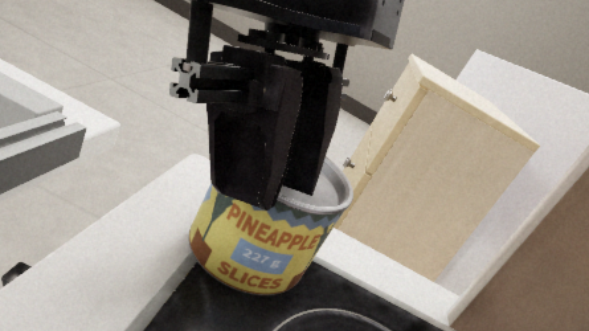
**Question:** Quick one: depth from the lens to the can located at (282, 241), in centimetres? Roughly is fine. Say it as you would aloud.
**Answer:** Seventeen centimetres.

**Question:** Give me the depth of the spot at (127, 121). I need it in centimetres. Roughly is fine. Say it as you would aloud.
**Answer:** One hundred twenty-eight centimetres.

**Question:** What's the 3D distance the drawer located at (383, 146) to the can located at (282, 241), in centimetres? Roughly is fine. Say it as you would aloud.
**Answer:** Forty-seven centimetres.

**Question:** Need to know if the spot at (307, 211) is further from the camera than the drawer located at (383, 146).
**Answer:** No.

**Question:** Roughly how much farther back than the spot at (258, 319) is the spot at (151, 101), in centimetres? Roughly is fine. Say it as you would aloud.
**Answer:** One hundred twenty-nine centimetres.

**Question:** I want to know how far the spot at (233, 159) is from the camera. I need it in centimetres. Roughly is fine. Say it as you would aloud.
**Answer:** Fourteen centimetres.

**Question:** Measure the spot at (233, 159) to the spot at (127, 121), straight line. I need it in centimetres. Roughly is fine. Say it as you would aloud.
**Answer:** One hundred twenty-four centimetres.

